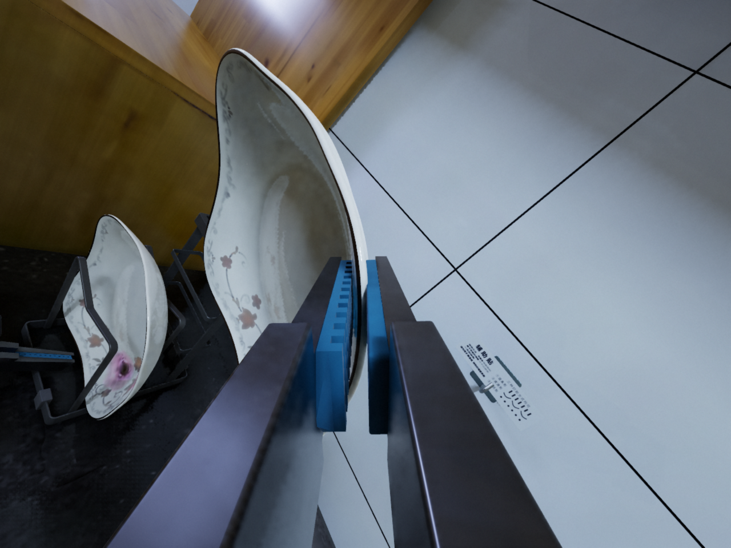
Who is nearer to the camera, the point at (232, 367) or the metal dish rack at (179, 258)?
metal dish rack at (179, 258)
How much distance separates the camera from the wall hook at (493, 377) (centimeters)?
31.9
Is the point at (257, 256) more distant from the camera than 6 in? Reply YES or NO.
YES
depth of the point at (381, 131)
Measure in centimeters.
44.0
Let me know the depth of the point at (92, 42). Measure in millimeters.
266
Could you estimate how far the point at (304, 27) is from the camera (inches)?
20.4
